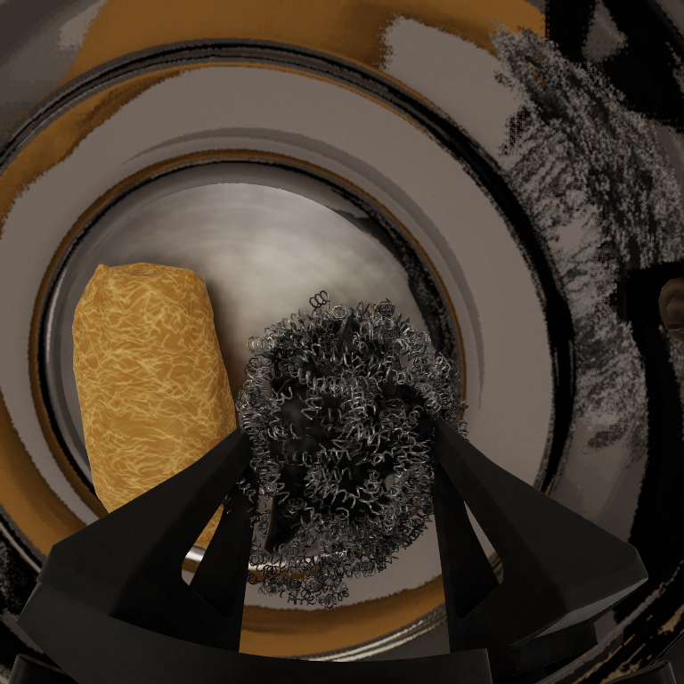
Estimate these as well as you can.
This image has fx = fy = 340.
What's the depth of the gray steel wool scrubber at (x=340, y=382) in this frame?
Answer:
9.7 cm.
Ranking pixel (x=255, y=616) and pixel (x=502, y=262) by distance from the camera, which comes out farther?
Answer:
Pixel (x=255, y=616).
Which of the two, pixel (x=151, y=128) or pixel (x=113, y=251), is further from the camera?
Answer:
Pixel (x=113, y=251).
dist pixel (x=113, y=251) to the gray steel wool scrubber at (x=340, y=382)?
Answer:
13.8 cm.
Tell me which of pixel (x=571, y=341) and pixel (x=435, y=559) is more distant from the lens.
Answer:
Pixel (x=435, y=559).
Quick check: how far is pixel (x=435, y=559) from pixel (x=571, y=341)?
Answer:
12.6 cm.
Depth to pixel (x=83, y=525), please.
Answer:
14.4 cm.
